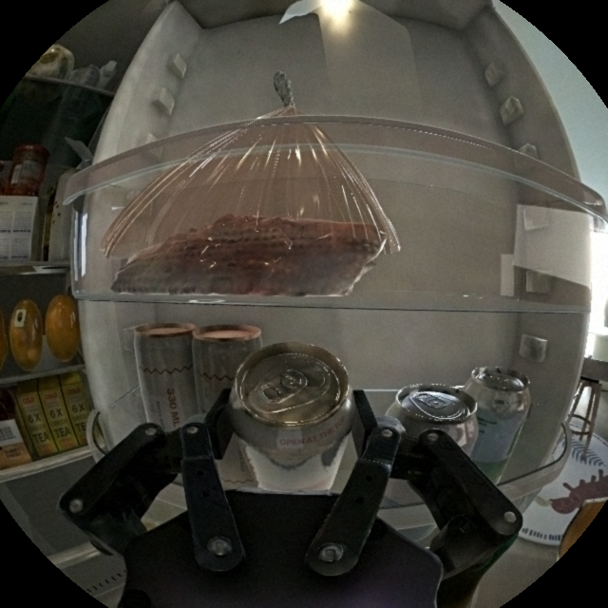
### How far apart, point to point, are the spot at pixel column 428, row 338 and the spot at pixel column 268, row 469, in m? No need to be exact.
0.17

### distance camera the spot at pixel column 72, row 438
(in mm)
289

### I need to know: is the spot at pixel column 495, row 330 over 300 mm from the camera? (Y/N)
N

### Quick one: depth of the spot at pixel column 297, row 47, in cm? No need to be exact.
18

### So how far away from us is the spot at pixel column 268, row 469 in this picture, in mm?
104

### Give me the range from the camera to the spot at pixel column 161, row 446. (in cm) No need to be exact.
8

